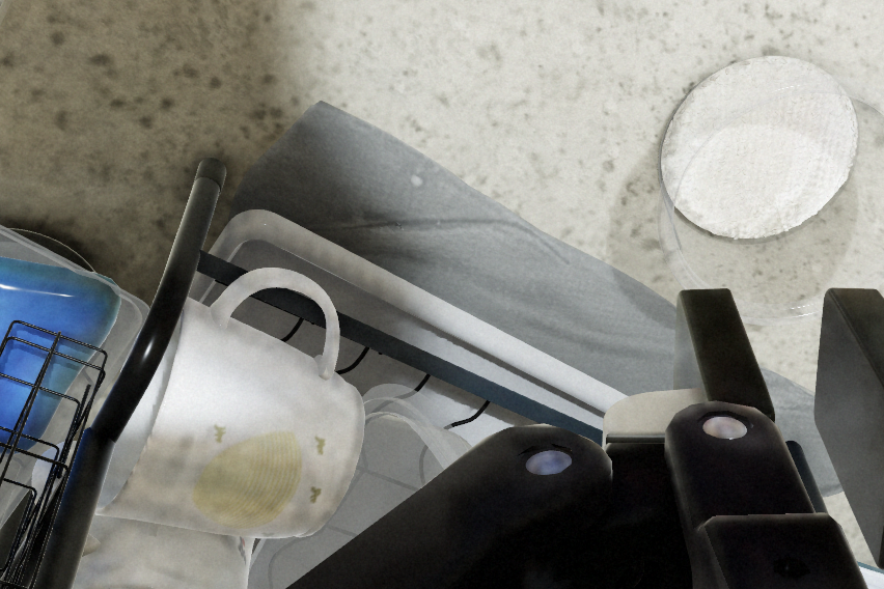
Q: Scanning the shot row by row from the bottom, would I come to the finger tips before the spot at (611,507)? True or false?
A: False
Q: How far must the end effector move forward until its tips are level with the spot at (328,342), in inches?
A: 14.6
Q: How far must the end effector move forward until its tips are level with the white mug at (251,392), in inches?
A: 13.0
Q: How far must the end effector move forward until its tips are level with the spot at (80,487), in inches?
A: 10.9
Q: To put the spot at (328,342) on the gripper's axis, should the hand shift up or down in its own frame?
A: down
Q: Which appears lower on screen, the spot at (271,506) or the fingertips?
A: The spot at (271,506)
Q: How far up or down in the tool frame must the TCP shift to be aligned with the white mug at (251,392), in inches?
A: down: 7.2
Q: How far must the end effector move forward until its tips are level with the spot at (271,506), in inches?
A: 12.6
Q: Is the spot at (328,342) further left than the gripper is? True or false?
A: True
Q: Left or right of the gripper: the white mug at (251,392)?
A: left
